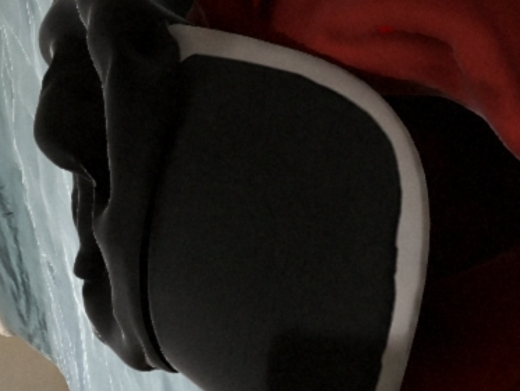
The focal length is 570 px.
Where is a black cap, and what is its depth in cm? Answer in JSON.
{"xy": [255, 296], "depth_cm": 13.5}
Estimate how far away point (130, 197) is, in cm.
15.3
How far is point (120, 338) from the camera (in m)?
0.186
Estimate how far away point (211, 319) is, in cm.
14.3
